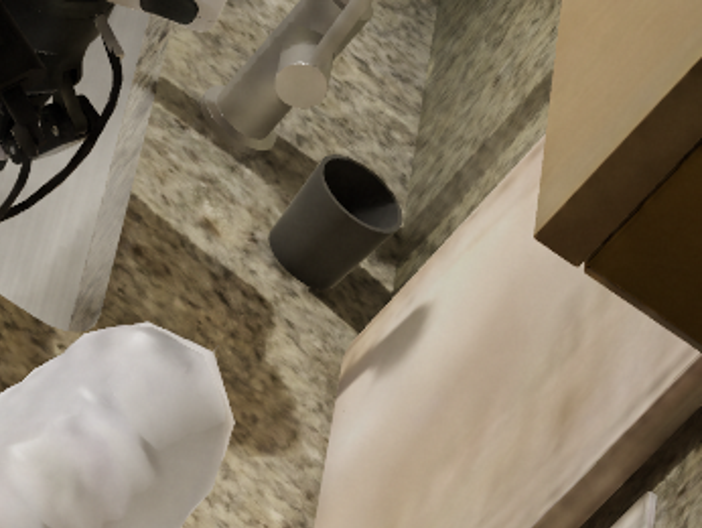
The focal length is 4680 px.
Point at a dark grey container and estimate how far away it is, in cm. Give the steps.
Pixel: (341, 238)
Endpoints: (285, 269), (378, 176)
Span in the image = sqrt((378 - 285)^2 + (269 - 176)^2) = 132 px
Real span ≈ 7.6 cm
Depth = focal length * real span / span in the image = 4680 * 7.6 / 132 = 269.5 cm
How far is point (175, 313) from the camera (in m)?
2.529
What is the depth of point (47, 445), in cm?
201.8
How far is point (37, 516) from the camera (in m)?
2.003
